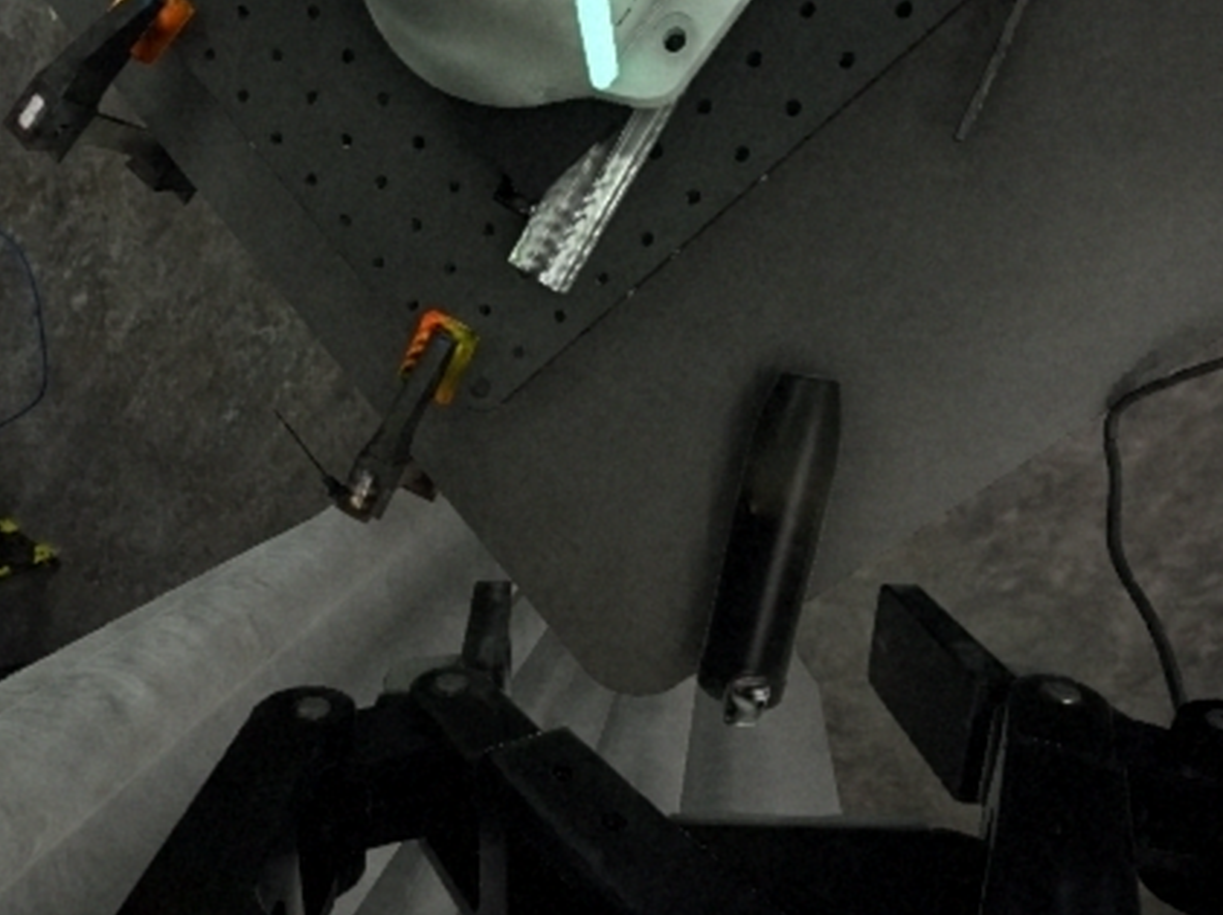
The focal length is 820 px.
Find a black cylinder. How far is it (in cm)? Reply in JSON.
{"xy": [791, 454], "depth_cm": 34.3}
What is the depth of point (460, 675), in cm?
11.8
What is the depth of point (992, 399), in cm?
35.4
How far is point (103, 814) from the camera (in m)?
0.427
